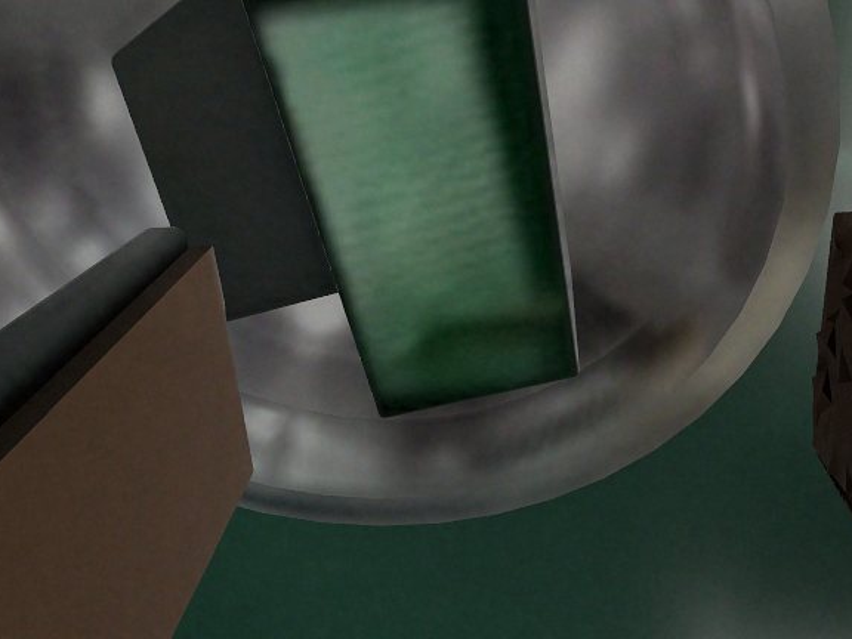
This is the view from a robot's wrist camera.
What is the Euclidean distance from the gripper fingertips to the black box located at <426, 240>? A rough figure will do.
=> The gap is 9 centimetres.
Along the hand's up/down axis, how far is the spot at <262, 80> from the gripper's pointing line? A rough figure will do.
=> Go 1 centimetre up.
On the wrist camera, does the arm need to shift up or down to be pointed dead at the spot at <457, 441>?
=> Camera frame says down.
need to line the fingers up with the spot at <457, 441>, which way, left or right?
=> My answer: left.
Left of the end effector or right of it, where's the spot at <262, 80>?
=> It's left for the spot at <262, 80>.
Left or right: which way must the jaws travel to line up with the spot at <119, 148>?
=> Pretty sure it's left.
